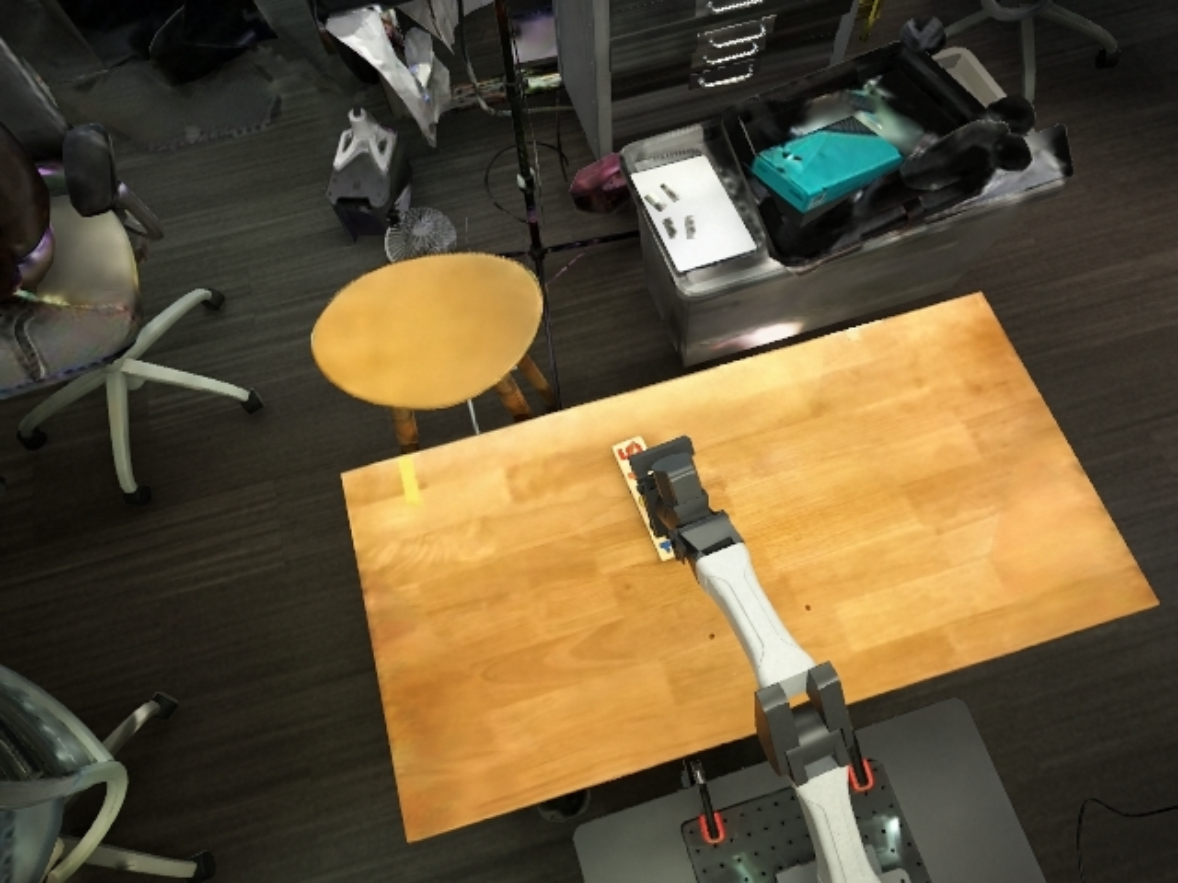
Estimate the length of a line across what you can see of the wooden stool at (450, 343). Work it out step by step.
Physical size ≈ 38.4 cm
Edge pixels: (327, 378), (540, 318)
Apparent size = √((540 - 327)² + (378 - 318)²) = 221 px
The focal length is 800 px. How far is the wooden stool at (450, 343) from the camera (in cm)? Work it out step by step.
Depth = focal length · physical size / apparent size = 800 · 38.4 / 221 = 139.0 cm
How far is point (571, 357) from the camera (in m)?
2.338
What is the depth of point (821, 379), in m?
1.415
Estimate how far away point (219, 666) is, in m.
2.043
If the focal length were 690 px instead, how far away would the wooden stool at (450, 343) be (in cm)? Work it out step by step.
Depth = focal length · physical size / apparent size = 690 · 38.4 / 221 = 119.9 cm
